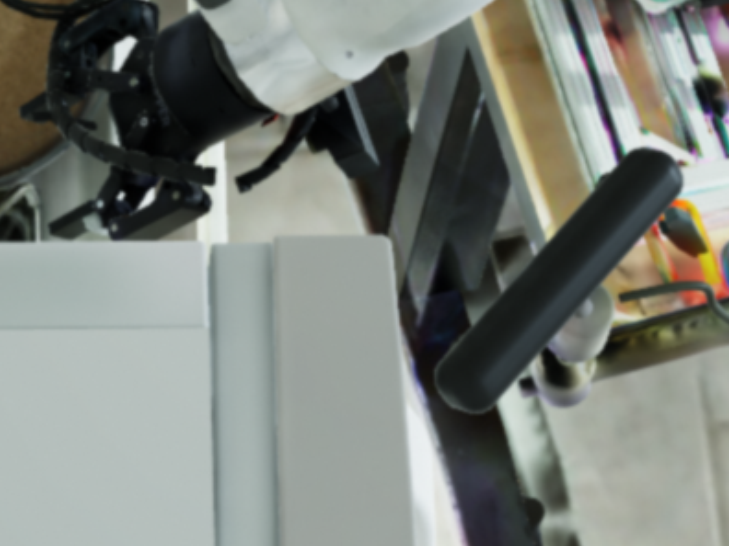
The picture puts the surface at (x=190, y=32) at a depth of one hundred sixty-five centimetres.
From the lens, the surface at (x=440, y=122) is about two hundred thirty-nine centimetres away.
The camera's distance to the surface at (x=343, y=541) comes out to one hundred thirteen centimetres.
Weighing the surface at (x=39, y=168) against the surface at (x=416, y=87) for camera distance, the nearer is the surface at (x=39, y=168).
The real-world distance between the surface at (x=273, y=293) and the surface at (x=440, y=122) is approximately one hundred twenty-three centimetres.
The estimated depth of the surface at (x=273, y=293) from the camera is one hundred seventeen centimetres.
